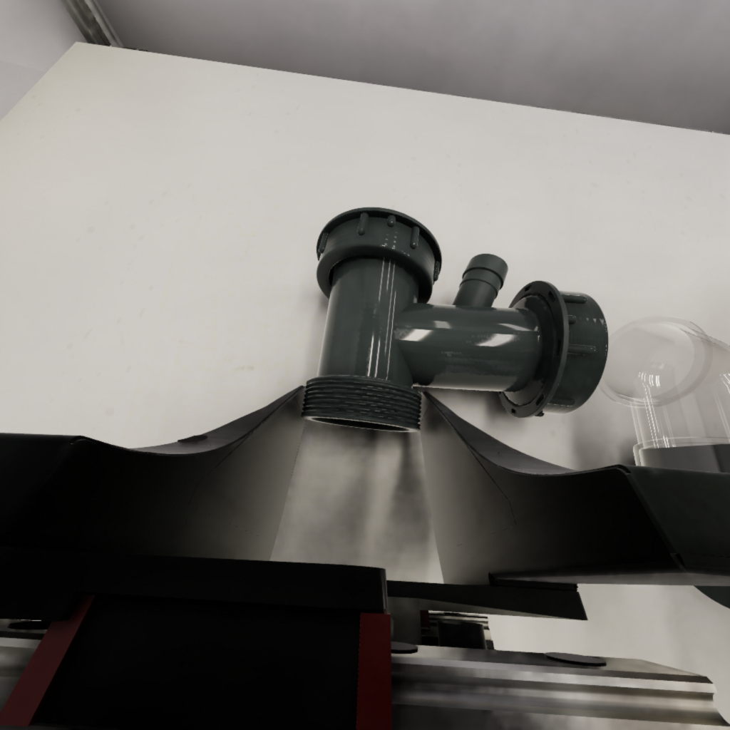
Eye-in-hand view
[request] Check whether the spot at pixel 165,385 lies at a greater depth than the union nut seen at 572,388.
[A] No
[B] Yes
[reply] [B]
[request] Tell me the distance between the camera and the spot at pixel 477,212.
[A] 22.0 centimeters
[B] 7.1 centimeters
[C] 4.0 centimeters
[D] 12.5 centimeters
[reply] [A]
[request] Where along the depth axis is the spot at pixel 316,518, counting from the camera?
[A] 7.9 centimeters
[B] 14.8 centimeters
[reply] [B]
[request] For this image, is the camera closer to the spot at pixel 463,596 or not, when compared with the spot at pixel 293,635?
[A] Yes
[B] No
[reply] [B]
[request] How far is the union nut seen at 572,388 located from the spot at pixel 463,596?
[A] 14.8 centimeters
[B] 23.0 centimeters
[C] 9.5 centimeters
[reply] [C]
